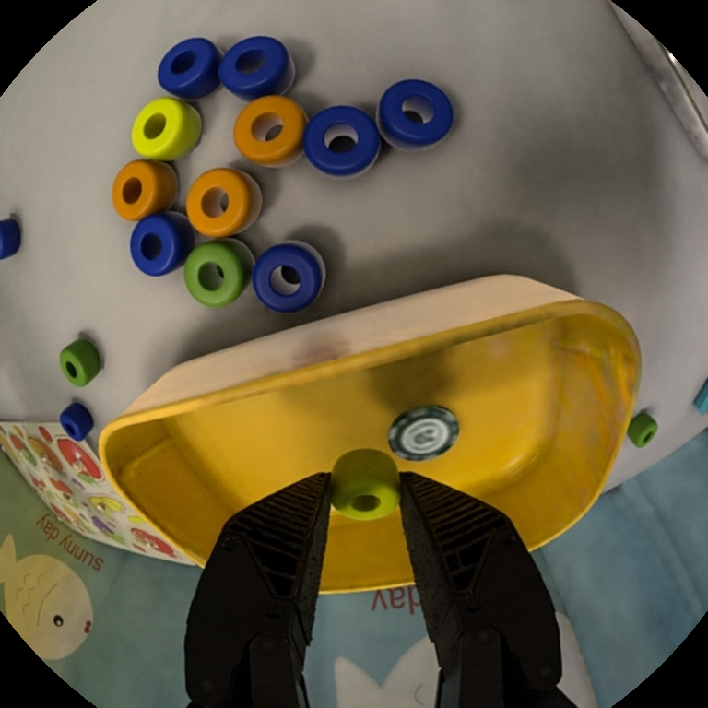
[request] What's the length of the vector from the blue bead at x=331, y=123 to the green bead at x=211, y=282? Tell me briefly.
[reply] Just about 79 millimetres.
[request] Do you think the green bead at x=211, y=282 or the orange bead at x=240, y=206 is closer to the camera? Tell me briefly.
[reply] The closer one is the orange bead.
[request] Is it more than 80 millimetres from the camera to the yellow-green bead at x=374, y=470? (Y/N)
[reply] Y
